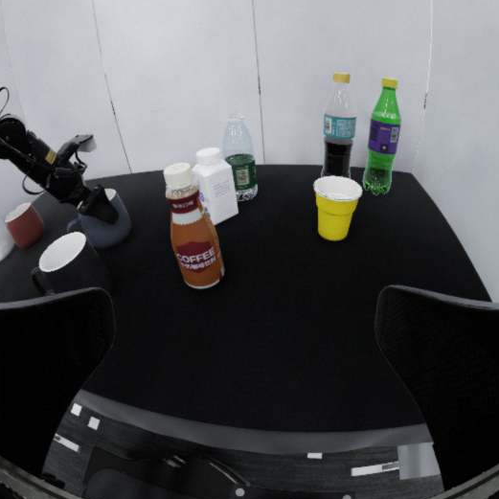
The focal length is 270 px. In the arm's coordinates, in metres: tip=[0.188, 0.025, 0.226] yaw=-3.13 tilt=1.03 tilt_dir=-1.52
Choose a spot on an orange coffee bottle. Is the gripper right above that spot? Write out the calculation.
Orange coffee bottle: pixel (192, 220)
Spot straight below the gripper: (265, 425)
Gap right in the image ≈ -0.071 m
Gap up in the image ≈ 0.184 m
Image right, in the arm's axes = (cos(yaw), sin(yaw)) = (cos(-3.13), sin(-3.13)) = (-1.000, -0.012)
Image up, in the arm's axes = (-sin(yaw), cos(yaw)) = (0.012, -1.000)
Move = gap right × image right + gap up × image up = -0.071 × (-1.000, -0.012) + 0.184 × (0.012, -1.000) = (0.073, -0.183) m
Goal = tip + move = (0.188, 0.025) + (0.073, -0.183) = (0.261, -0.158) m
Distance to move = √(0.073² + (-0.183)²) = 0.197 m
Lined up (within 0.02 m)? 0.197 ≥ 0.02, so no
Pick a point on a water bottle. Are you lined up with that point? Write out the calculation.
Water bottle: pixel (237, 137)
Spot straight below the gripper: (265, 425)
Gap right in the image ≈ -0.032 m
Gap up in the image ≈ 0.407 m
Image right, in the arm's axes = (cos(yaw), sin(yaw)) = (cos(-3.13), sin(-3.13)) = (-1.000, -0.012)
Image up, in the arm's axes = (-sin(yaw), cos(yaw)) = (0.012, -1.000)
Move = gap right × image right + gap up × image up = -0.032 × (-1.000, -0.012) + 0.407 × (0.012, -1.000) = (0.037, -0.407) m
Goal = tip + move = (0.188, 0.025) + (0.037, -0.407) = (0.225, -0.382) m
Distance to move = √(0.037² + (-0.407)²) = 0.409 m
Lined up (within 0.02 m)? 0.409 ≥ 0.02, so no
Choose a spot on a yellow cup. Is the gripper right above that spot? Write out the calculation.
Yellow cup: pixel (336, 189)
Spot straight below the gripper: (265, 425)
Gap right in the image ≈ 0.127 m
Gap up in the image ≈ 0.321 m
Image right, in the arm's axes = (cos(yaw), sin(yaw)) = (cos(-3.13), sin(-3.13)) = (-1.000, -0.012)
Image up, in the arm's axes = (-sin(yaw), cos(yaw)) = (0.012, -1.000)
Move = gap right × image right + gap up × image up = 0.127 × (-1.000, -0.012) + 0.321 × (0.012, -1.000) = (-0.123, -0.323) m
Goal = tip + move = (0.188, 0.025) + (-0.123, -0.323) = (0.065, -0.298) m
Distance to move = √((-0.123)² + (-0.323)²) = 0.346 m
Lined up (within 0.02 m)? 0.346 ≥ 0.02, so no
